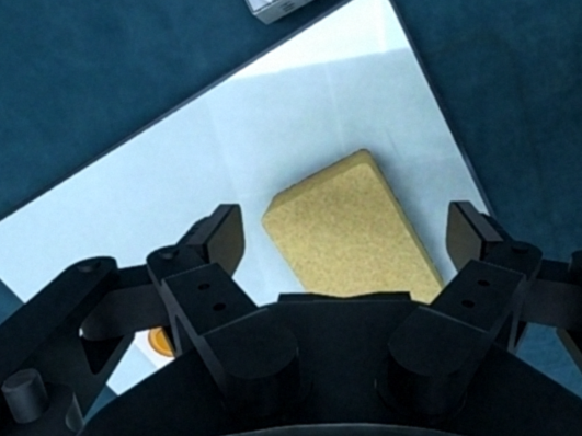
> Camera view: point <84, 226> left or right of the gripper?
left
> From the wrist cam's point of view, where is point <122, 32> relative to the gripper's aim, horizontally and vertically? Measure in m.
left 0.119m; up 0.074m
> For alignment with point <84, 226>, how much vertical motion in the tool frame does the gripper need? Measure in m.
down 0.036m
> Find the depth of point <122, 32>. Measure in m.
0.204m
> Along the tool's pointing axis, how far past the tip is point <84, 226>? Measure in m.
0.075m
